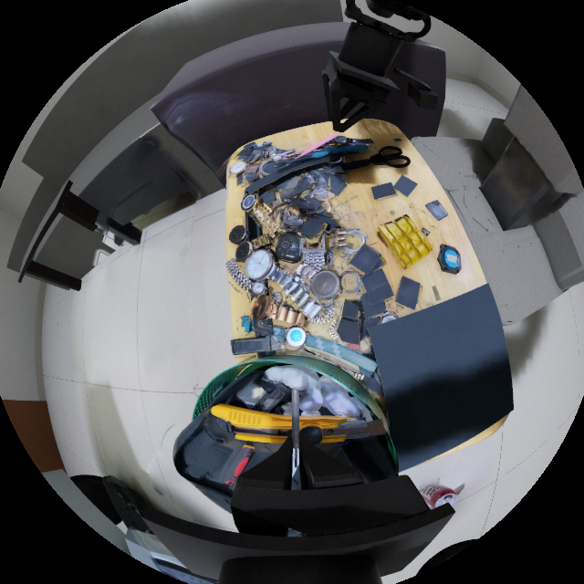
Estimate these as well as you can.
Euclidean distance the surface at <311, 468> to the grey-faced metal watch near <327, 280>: 9.7 in
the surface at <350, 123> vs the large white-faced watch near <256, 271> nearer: The surface at <350, 123>
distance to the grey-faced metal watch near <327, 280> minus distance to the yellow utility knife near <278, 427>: 3.8 in
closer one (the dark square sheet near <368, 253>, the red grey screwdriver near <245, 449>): The red grey screwdriver
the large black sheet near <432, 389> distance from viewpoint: 8.9 in
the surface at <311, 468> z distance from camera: 2.6 in
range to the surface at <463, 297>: 9.9 in
